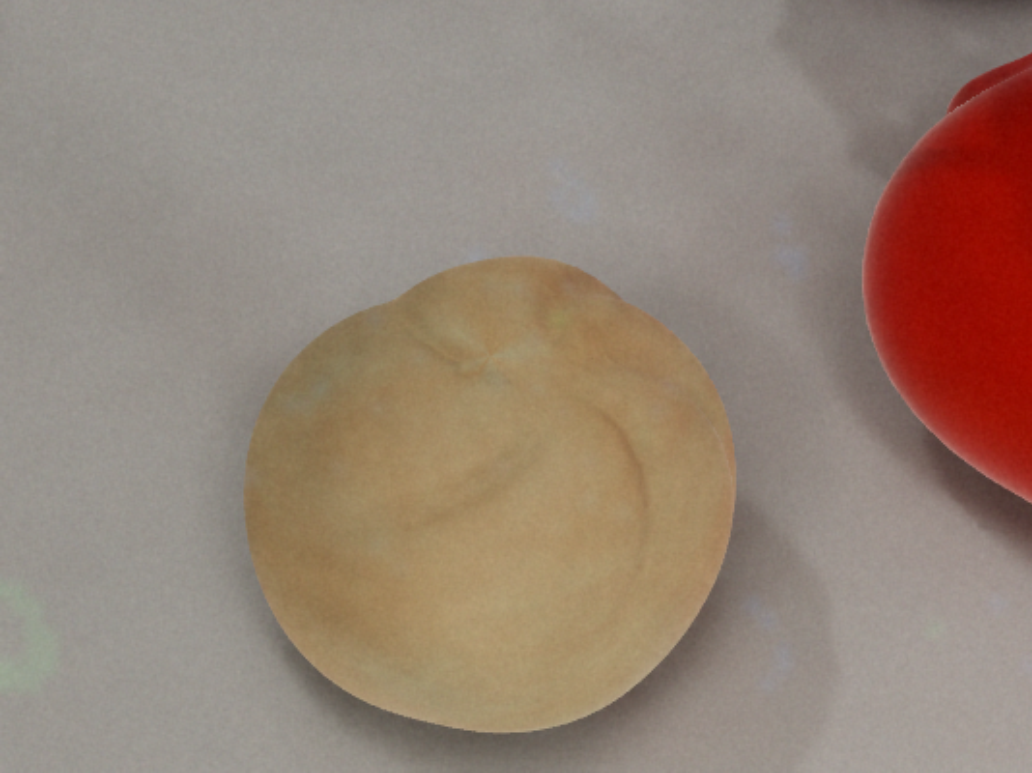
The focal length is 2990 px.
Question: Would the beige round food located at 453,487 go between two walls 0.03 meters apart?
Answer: No

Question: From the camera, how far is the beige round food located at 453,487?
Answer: That's 0.327 meters.

